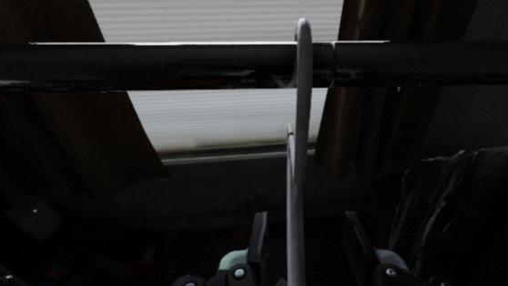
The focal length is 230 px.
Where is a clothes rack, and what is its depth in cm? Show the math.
Location: (239, 70)
Edge pixels: (145, 42), (146, 90)
Size in pixels = sqrt((146 - 145)^2 + (90 - 42)^2) = 48 px
Real size: about 2.3 cm
Depth = focal length * real size / size in pixels = 230 * 2.3 / 48 = 11.0 cm
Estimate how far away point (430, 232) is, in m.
0.319
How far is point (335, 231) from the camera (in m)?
1.737
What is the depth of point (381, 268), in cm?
9.4
